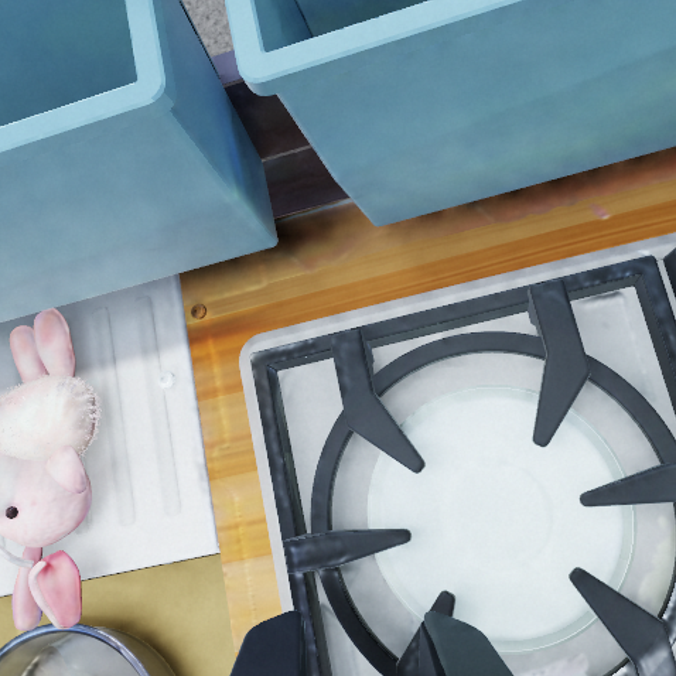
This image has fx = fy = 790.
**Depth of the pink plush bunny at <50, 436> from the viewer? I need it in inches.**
That's 10.6 in.

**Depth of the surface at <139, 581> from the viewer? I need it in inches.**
That's 14.9 in.

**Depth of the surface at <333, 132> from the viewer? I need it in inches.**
That's 6.1 in.

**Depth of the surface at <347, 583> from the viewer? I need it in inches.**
That's 10.1 in.

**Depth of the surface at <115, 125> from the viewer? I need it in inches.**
That's 5.2 in.

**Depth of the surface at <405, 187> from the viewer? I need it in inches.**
That's 7.9 in.

